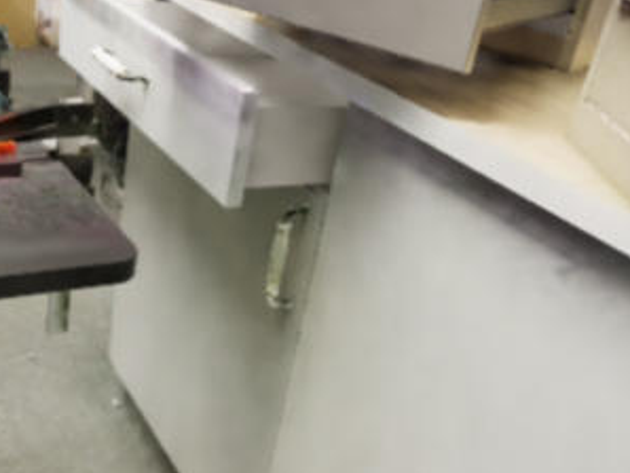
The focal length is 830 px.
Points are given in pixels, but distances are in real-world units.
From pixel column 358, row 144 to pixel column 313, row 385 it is 30.5 centimeters.
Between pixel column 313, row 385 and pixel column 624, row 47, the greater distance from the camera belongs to pixel column 313, row 385.
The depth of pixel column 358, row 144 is 89.8 centimeters.
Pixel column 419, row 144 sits 81.7 centimeters from the camera.
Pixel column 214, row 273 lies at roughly 121.0 centimeters from the camera.
